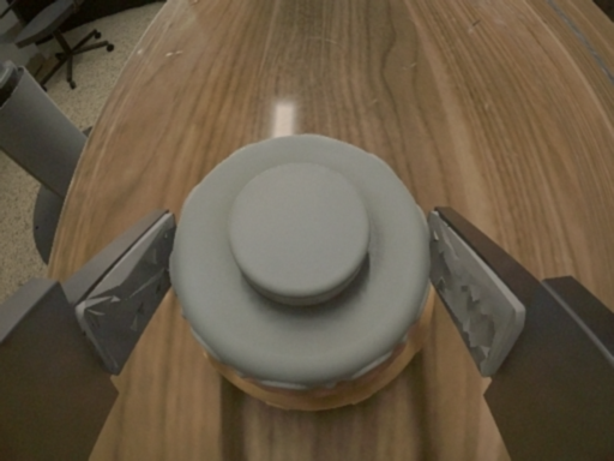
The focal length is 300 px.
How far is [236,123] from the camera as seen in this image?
5.77 inches

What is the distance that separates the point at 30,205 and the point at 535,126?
1853mm

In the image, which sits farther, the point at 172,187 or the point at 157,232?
the point at 172,187

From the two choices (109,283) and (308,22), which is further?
(308,22)

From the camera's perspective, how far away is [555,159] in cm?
14.1

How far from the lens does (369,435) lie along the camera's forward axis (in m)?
0.097

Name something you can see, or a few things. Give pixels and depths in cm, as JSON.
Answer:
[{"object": "blue gray ring", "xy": [262, 277], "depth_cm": 4.9}]

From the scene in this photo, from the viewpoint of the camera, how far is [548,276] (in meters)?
0.116

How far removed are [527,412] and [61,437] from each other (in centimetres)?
6.6

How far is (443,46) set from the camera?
0.173m

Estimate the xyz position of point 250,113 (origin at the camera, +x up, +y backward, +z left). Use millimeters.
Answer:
(61, -149, 30)

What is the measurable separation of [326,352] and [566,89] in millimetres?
277

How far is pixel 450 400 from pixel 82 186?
209mm

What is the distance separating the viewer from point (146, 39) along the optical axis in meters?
0.182

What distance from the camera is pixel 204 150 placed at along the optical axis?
0.141 meters

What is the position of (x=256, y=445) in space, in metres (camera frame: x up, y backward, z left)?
(-0.083, -0.096, 0.020)

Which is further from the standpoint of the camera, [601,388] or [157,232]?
[157,232]

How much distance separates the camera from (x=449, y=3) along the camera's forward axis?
201 mm
